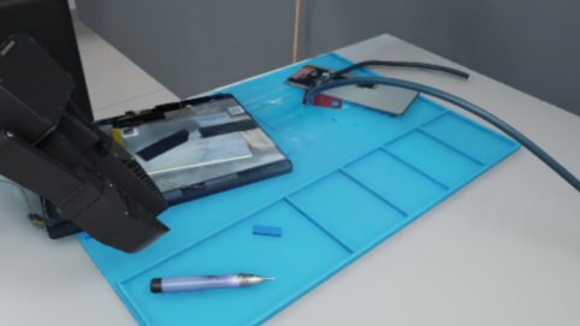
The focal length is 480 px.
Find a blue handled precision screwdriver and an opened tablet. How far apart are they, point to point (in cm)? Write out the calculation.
Blue handled precision screwdriver: at (215, 282), depth ≈ 36.7 cm
Opened tablet: at (265, 155), depth ≈ 49.6 cm
Offset in the image plane ≈ 11.3 cm
Depth offset = 49.6 - 36.7 = 12.9 cm
Straight-line distance = sqrt(offset in the image plane^2 + depth offset^2) = sqrt(11.3^2 + 12.9^2) = 17.1 cm
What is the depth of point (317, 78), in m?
0.618
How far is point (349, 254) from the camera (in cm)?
40.7
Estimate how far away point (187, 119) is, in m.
0.537
